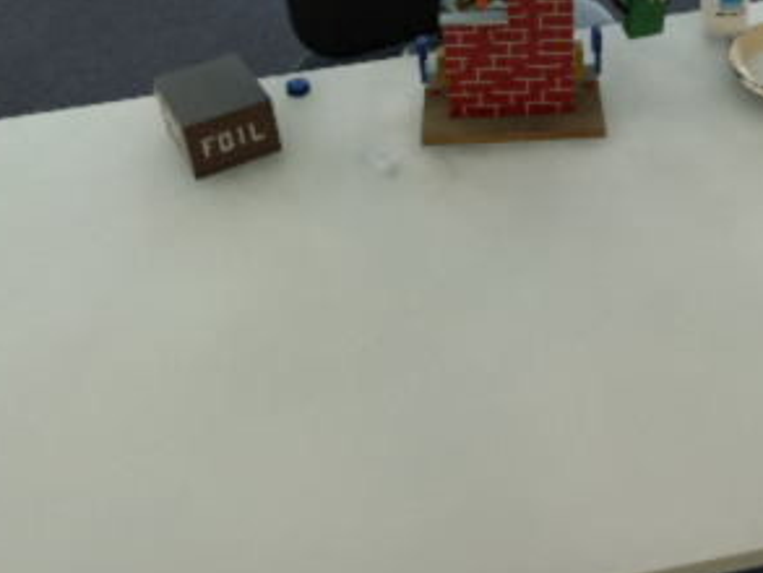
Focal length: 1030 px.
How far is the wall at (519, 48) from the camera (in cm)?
124.7
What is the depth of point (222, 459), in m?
0.889
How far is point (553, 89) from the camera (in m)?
1.227
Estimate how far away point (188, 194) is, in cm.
119.4
